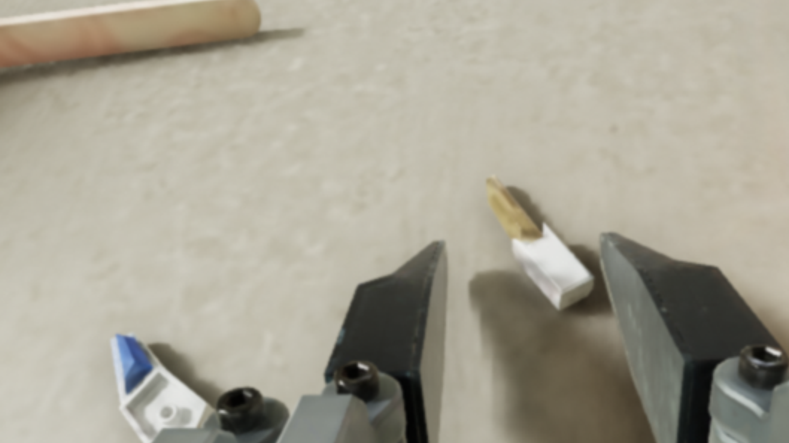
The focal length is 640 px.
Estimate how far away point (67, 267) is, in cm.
15.6
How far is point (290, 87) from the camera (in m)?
0.18
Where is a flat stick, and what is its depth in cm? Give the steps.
Pixel: (239, 20)
Endpoints: (61, 10), (67, 59)
Size in pixels = √((67 − 61)² + (59 − 10)²) = 49 px
Actual size ≈ 1.5 cm
Depth = focal length × actual size ÷ size in pixels = 640 × 1.5 ÷ 49 = 19.6 cm
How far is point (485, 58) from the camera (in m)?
0.18
